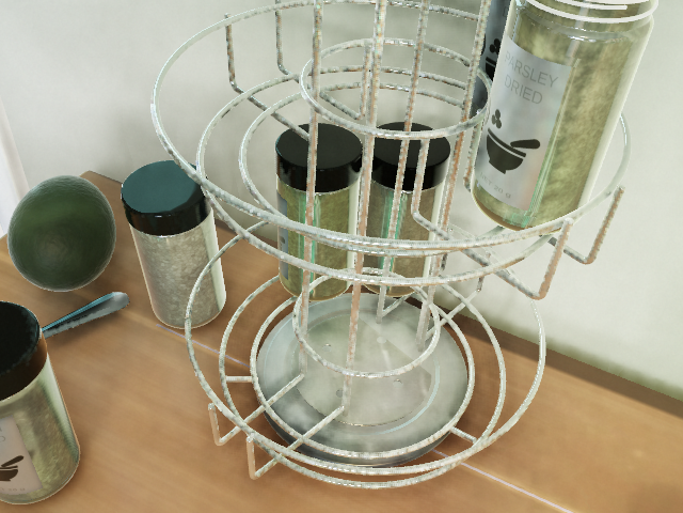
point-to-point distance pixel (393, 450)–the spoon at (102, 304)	19.2 centimetres
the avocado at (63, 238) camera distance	39.2 centimetres
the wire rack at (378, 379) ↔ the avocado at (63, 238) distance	18.8 centimetres
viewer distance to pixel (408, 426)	35.9 centimetres
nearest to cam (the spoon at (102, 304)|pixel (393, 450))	pixel (393, 450)
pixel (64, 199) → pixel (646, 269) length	32.3 centimetres
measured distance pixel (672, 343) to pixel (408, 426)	16.6 centimetres
